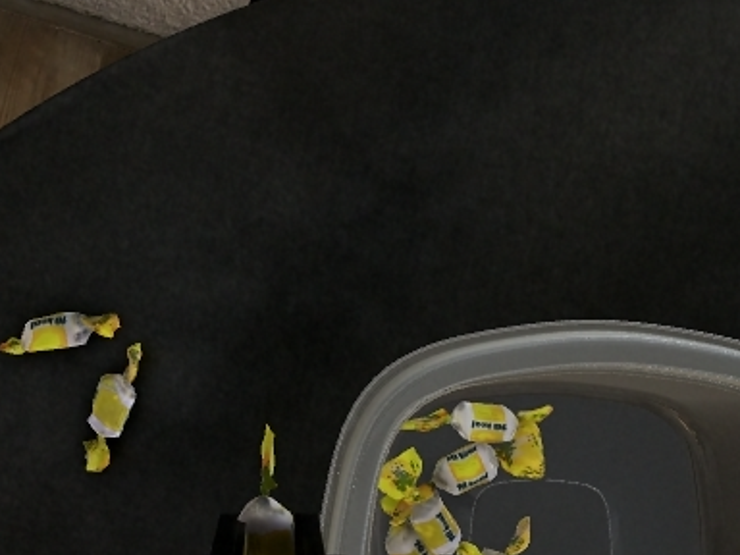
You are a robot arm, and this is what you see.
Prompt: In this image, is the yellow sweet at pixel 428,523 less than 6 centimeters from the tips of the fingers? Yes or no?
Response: no

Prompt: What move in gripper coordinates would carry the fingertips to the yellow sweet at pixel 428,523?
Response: right by 5.8 centimeters, down by 1.6 centimeters, forward by 7.8 centimeters

